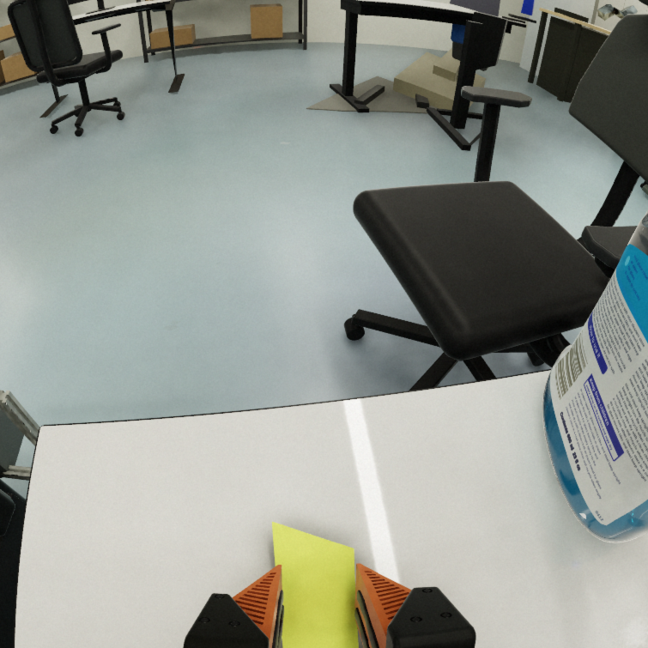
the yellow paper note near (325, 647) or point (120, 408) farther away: point (120, 408)
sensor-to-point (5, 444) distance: 25.0 in
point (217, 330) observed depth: 51.5 in
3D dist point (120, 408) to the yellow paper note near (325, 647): 43.6 in
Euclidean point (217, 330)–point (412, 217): 27.7 in
